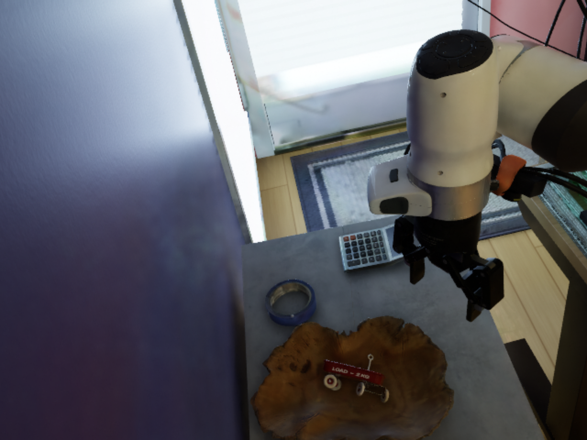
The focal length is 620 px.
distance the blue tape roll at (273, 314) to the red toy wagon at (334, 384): 0.215 metres
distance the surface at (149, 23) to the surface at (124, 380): 0.644 metres
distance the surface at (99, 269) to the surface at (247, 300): 0.723 metres
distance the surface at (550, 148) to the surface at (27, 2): 0.459 metres
